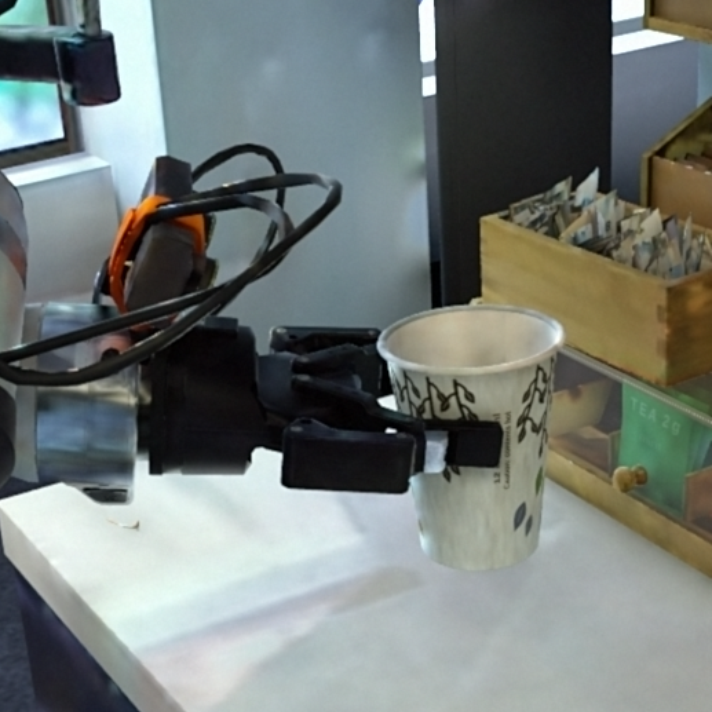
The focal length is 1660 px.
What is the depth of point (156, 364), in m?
0.777
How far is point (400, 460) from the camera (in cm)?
75.2
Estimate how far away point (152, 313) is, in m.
0.620
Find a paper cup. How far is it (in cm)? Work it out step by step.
Position in the image: (431, 357)
Edge pixels: (442, 564), (476, 304)
Size in pixels = sqrt((476 - 442)**2 + (564 - 304)**2) = 262 px
Physical size ~ 13.2 cm
Distance = focal length * physical size / size in pixels = 1660 * 13.2 / 262 = 83.6 cm
